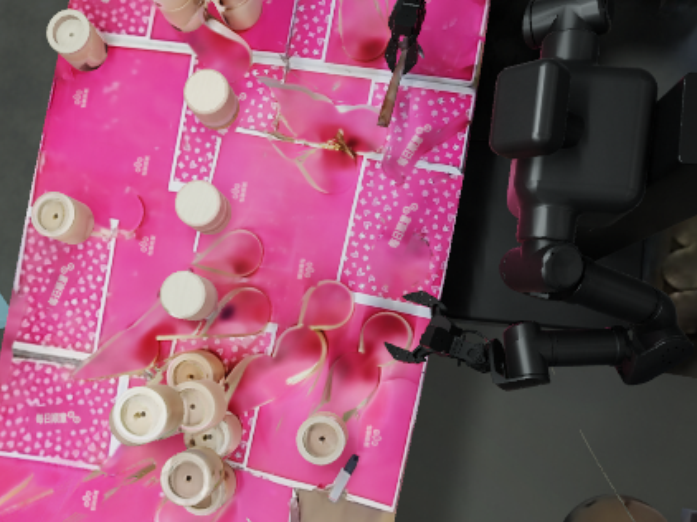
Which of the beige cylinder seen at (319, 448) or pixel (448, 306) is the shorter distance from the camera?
The beige cylinder seen at (319, 448)

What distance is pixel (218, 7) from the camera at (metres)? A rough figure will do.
Approximately 1.8 m

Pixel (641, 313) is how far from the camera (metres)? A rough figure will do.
Approximately 1.3 m

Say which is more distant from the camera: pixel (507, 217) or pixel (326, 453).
Pixel (507, 217)

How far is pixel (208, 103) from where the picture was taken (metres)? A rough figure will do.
Approximately 1.8 m

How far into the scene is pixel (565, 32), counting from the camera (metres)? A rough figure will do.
Approximately 1.2 m

